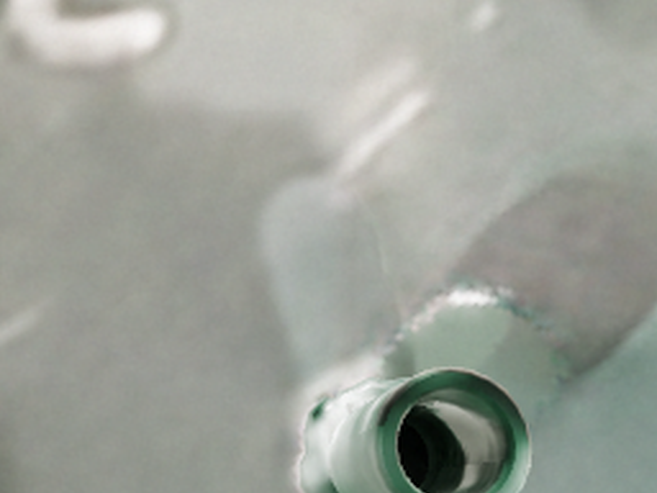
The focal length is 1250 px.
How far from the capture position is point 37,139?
190 millimetres

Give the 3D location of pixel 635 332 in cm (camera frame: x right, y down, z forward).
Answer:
(4.6, 1.3, 19.2)

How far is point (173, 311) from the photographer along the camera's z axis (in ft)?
0.608

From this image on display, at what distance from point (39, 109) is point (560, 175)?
0.267 feet

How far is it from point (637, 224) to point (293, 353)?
5.7 centimetres

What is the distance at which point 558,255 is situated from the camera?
0.195 meters

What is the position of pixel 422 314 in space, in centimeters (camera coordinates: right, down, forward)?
(1.4, 1.0, 19.0)

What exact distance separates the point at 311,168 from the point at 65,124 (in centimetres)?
3.9

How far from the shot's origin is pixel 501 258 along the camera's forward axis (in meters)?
0.193

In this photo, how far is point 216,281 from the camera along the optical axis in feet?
0.615

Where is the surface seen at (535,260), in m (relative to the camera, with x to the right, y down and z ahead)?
(0.031, 0.002, 0.194)

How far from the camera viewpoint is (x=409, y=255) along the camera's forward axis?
0.192 m

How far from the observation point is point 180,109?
0.638 ft

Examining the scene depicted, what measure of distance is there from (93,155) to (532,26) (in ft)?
0.240

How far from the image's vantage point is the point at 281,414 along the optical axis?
0.183 meters

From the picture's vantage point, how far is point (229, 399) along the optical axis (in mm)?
183
